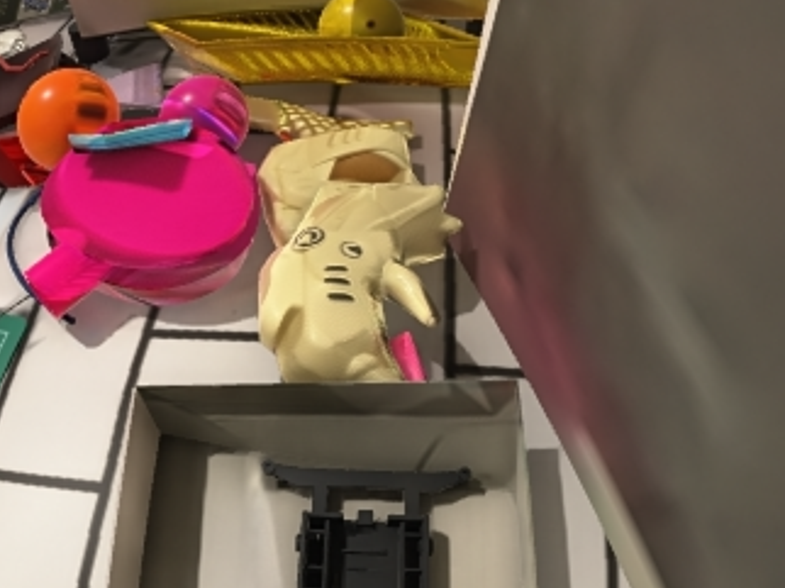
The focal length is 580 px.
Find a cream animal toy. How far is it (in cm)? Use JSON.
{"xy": [383, 228], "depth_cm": 23.9}
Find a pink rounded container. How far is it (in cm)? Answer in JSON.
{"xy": [157, 215], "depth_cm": 25.0}
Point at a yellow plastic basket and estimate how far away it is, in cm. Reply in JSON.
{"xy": [281, 30], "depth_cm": 37.9}
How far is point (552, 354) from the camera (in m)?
0.23
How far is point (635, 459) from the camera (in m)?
0.19
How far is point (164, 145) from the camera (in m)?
0.27
